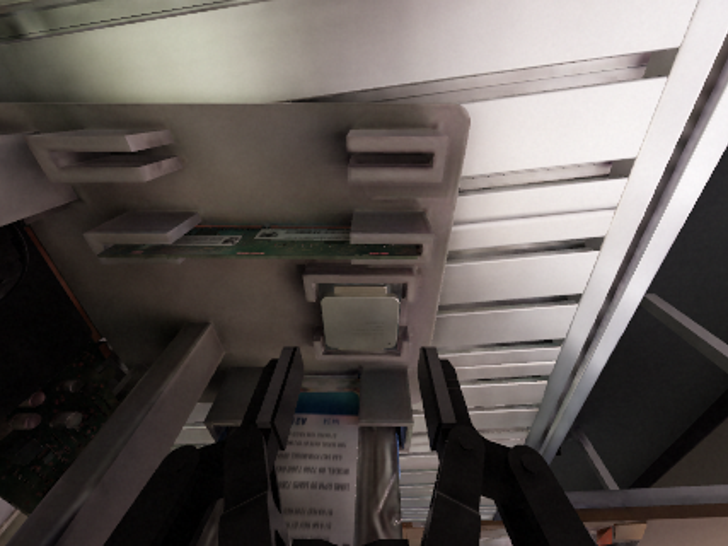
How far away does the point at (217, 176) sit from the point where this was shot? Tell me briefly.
Maybe 125 millimeters.
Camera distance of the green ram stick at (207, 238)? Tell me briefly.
Roughly 125 millimeters.
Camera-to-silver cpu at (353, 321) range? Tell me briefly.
151 millimeters or so.
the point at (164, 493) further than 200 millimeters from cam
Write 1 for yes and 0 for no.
0
